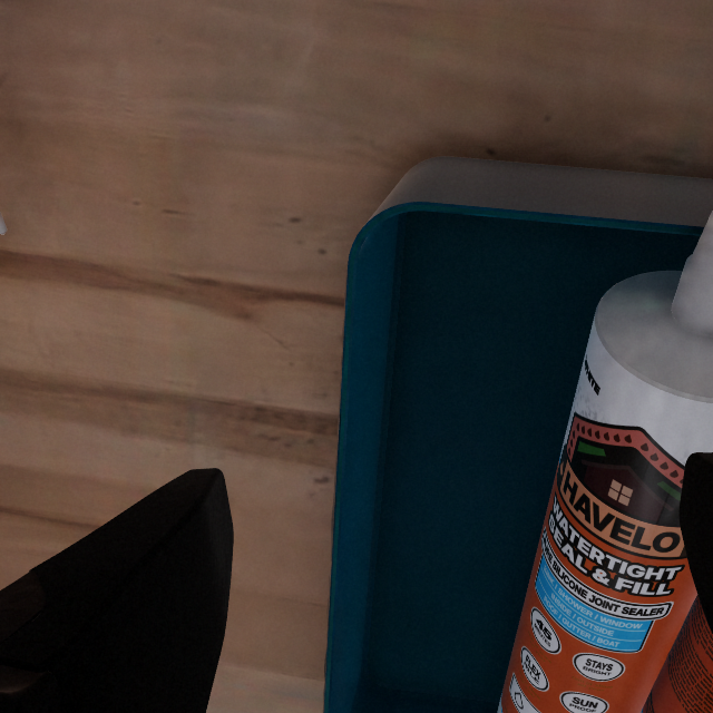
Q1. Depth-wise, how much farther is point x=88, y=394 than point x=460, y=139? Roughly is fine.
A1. 6 cm

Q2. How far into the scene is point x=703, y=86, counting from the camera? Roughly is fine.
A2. 24 cm

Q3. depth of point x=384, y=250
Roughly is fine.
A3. 25 cm

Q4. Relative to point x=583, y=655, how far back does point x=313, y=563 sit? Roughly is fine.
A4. 9 cm

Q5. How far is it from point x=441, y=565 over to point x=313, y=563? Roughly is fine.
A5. 5 cm

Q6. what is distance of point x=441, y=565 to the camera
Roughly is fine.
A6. 34 cm

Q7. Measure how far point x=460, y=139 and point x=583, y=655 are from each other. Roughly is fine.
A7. 16 cm

